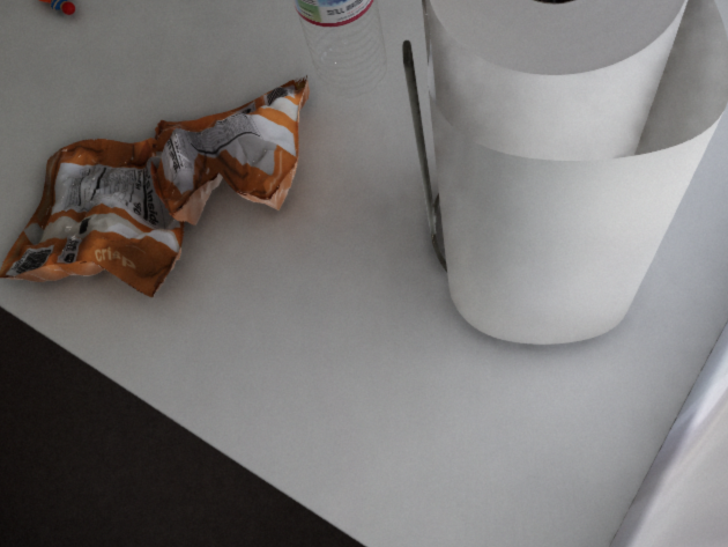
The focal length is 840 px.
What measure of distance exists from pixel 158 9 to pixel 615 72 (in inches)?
21.04

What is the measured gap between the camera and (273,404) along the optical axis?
63.1cm

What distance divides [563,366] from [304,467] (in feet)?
0.662

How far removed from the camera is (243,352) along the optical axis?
65.0cm

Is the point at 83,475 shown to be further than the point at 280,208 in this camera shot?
Yes

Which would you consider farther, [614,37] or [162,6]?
[162,6]

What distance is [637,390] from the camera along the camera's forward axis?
60.1cm

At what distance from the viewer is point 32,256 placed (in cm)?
67.6

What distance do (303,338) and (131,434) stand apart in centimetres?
87.1

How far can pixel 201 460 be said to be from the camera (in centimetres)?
138.4

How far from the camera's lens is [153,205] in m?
0.686

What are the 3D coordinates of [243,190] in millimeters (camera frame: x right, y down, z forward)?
(-94, -65, 655)

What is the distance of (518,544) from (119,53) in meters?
0.545

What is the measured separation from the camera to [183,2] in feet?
2.579

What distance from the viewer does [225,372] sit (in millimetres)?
645

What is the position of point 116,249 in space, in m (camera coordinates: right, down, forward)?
(-0.189, -0.019, 0.643)

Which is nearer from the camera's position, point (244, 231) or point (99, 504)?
point (244, 231)

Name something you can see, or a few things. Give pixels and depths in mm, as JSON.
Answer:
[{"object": "paper towel holder", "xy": [410, 83], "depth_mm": 464}, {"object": "orange snack bag", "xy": [260, 140], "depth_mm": 648}, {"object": "white paper towel roll", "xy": [561, 250], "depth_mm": 447}, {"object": "water bottle", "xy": [347, 41], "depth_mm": 647}]
